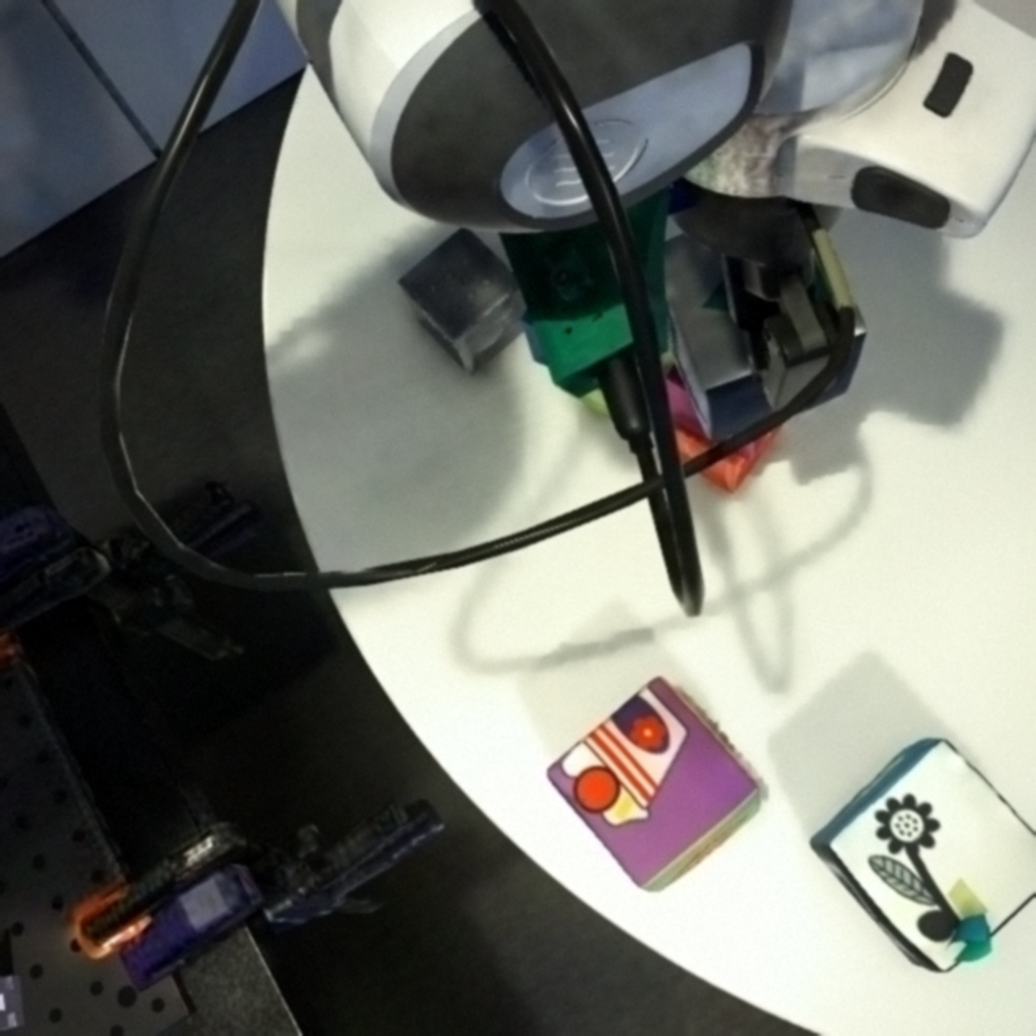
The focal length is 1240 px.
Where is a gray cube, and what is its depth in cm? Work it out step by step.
Position in the image: (488, 318)
Opposite edges: (429, 254), (508, 346)
Size in the image = √((508 − 429)² + (346 − 254)²) = 121 px
Actual size ≈ 7.6 cm
Distance from the camera = focal length × actual size ÷ size in the image = 1240 × 7.6 ÷ 121 = 77.9 cm
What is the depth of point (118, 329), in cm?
28.2
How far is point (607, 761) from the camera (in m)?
0.613
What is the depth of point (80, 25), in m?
1.478
